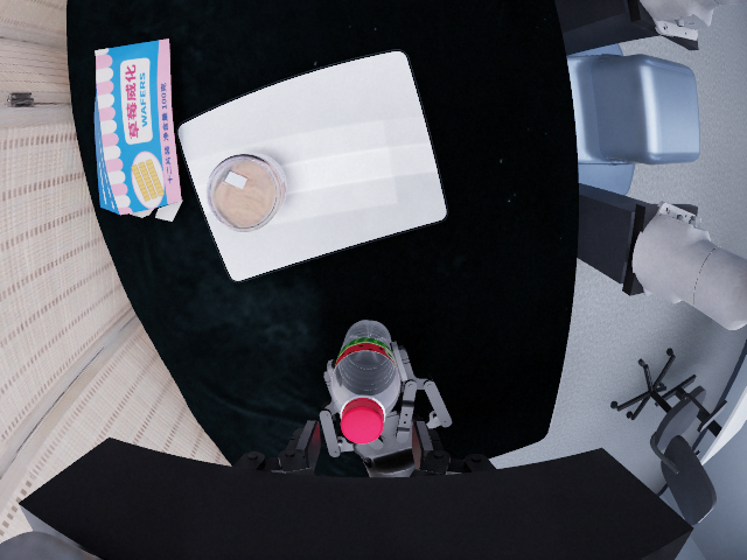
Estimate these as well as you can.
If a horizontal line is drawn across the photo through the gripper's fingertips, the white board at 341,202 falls above it.
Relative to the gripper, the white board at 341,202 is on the left.
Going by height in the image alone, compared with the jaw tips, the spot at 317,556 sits lower.
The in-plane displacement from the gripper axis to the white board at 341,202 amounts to 35 millimetres to the left and 178 millimetres up.
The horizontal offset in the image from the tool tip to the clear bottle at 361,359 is 5 millimetres to the left.
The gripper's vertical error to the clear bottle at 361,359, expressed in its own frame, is 27 millimetres up.
